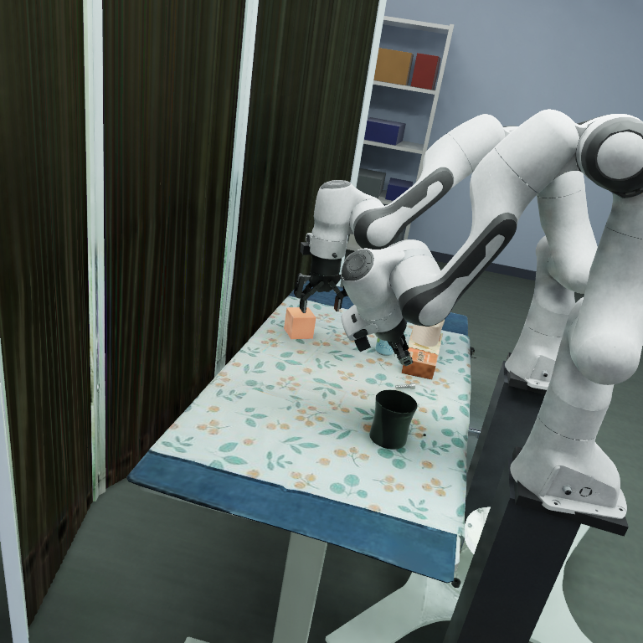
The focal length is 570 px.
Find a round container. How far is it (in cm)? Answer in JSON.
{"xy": [425, 340], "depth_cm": 159.2}
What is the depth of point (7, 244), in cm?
111.0
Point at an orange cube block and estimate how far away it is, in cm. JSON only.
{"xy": [301, 328], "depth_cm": 161.0}
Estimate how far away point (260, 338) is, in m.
1.59
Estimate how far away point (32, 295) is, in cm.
124.5
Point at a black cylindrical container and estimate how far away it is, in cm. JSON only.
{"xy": [398, 420], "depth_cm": 117.9}
